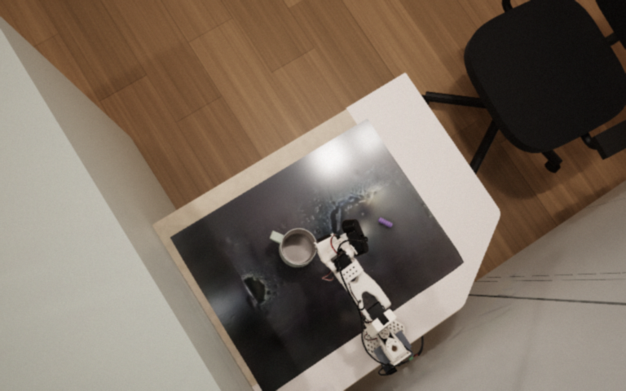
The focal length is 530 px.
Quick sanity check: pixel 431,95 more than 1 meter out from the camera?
Yes.

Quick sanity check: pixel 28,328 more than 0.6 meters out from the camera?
Yes.

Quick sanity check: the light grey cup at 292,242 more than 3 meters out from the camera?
No.

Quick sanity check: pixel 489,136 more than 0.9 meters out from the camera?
Yes.

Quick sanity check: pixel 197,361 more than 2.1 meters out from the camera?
No.

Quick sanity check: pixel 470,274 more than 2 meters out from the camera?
No.

